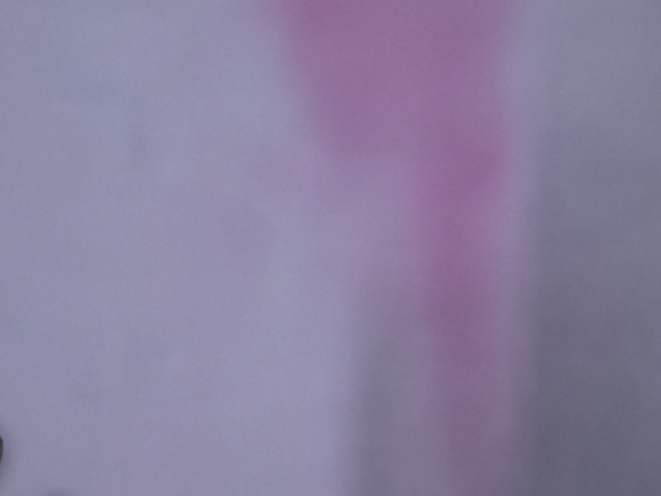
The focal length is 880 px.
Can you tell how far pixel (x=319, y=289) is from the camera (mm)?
357
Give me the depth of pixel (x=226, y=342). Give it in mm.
363
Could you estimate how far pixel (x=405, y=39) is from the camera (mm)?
345
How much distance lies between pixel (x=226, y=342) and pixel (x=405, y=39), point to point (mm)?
143
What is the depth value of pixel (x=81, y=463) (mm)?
373
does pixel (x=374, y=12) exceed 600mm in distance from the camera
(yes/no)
No.
